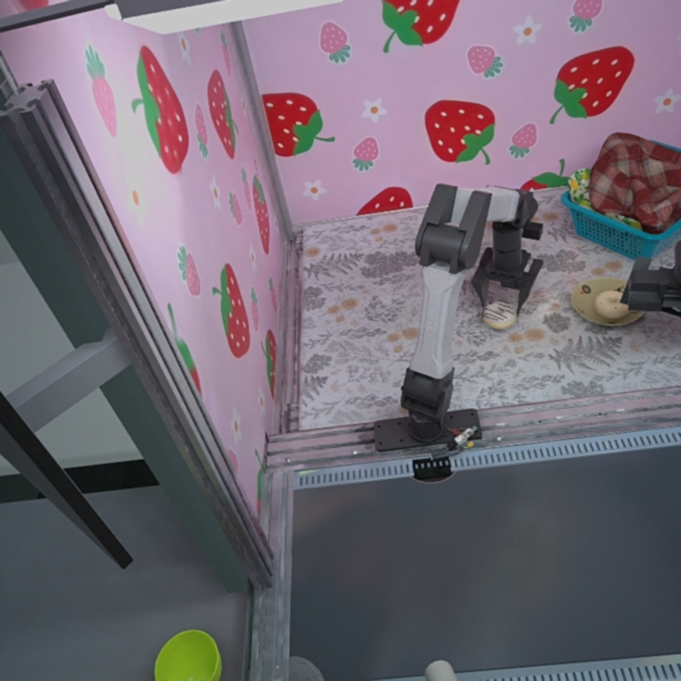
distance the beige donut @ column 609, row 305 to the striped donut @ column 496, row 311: 0.23 m.
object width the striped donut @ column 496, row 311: 0.07 m.
